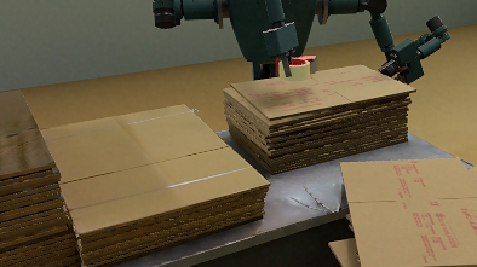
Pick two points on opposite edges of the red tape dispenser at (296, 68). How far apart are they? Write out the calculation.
True span ≈ 13.4 cm
Edges: (276, 68), (316, 68)
Span in pixels = 316 − 276 = 40 px
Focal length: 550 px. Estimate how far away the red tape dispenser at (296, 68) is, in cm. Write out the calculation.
Depth = focal length × true span / span in pixels = 550 × 13.4 / 40 = 184.2 cm
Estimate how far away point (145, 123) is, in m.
1.754
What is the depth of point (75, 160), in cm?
151.8
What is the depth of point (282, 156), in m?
1.736
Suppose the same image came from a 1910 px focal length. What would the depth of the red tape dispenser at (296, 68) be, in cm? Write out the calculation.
Depth = focal length × true span / span in pixels = 1910 × 13.4 / 40 = 639.9 cm
